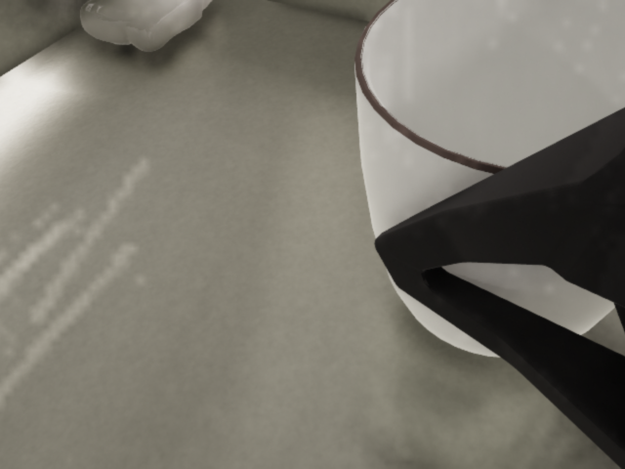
I wonder if pixel x=357, y=215 is further away from the camera than pixel x=356, y=461.
A. No B. Yes
B

Pixel x=356, y=461 is how far from pixel x=265, y=305?
A. 1.3 inches B. 2.4 inches C. 4.4 inches
B

If I drew a straight line from pixel x=255, y=91 to pixel x=524, y=188, how long would it be?
A. 4.2 inches B. 8.9 inches
B

